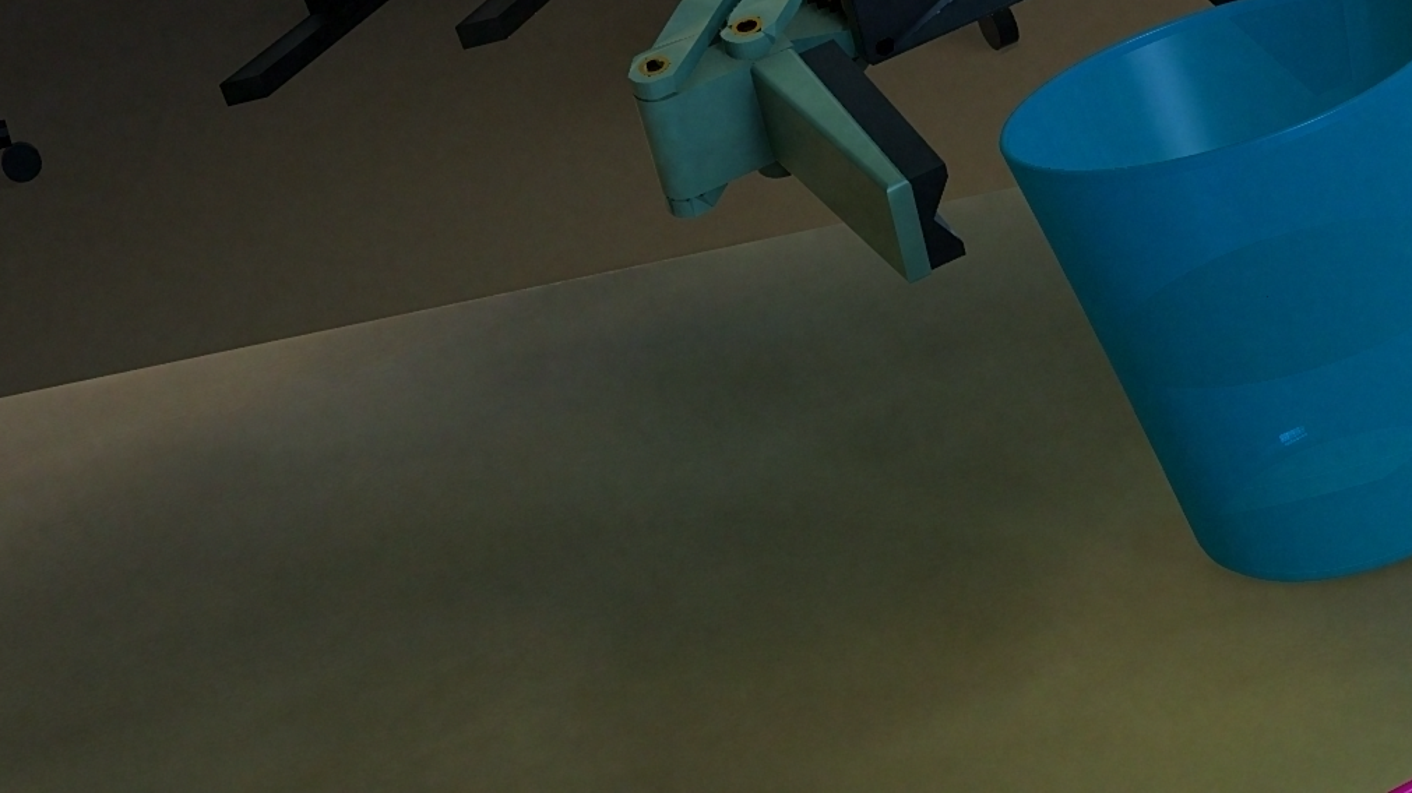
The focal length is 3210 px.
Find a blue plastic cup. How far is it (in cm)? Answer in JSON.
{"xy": [1295, 331], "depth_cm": 51.3}
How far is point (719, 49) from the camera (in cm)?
61.3
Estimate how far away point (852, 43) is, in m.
0.642
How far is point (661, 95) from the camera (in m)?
0.602
